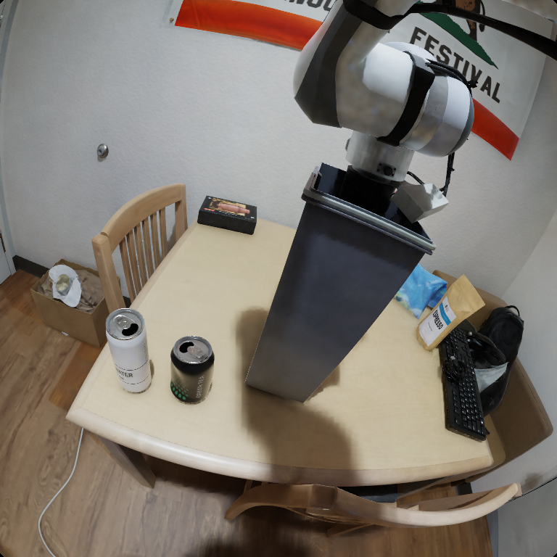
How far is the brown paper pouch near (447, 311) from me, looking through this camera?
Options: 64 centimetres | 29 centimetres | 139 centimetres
64 centimetres
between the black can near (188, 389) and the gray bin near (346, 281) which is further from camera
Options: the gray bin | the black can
the black can
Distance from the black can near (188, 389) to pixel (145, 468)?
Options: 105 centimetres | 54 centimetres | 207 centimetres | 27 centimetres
54 centimetres
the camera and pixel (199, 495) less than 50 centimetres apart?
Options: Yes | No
No
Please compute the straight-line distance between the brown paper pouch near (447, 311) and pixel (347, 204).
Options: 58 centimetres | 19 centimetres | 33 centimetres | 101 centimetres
58 centimetres
